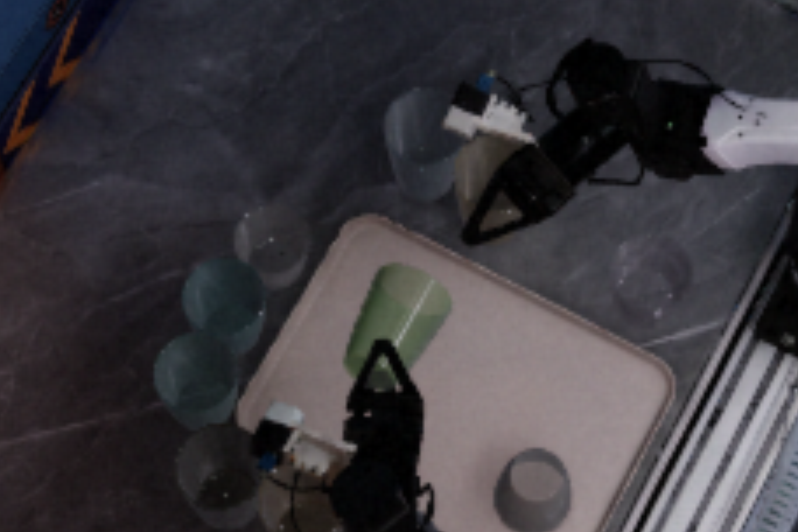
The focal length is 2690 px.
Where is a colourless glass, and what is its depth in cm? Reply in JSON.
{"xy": [656, 260], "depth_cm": 273.5}
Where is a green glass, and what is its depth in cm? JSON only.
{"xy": [404, 302], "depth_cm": 244.1}
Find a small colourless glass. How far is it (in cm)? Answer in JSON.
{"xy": [274, 225], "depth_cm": 270.2}
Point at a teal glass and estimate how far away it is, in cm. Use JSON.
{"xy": [180, 379], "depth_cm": 264.5}
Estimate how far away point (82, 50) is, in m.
2.808
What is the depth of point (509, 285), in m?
2.730
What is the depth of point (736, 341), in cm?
283.4
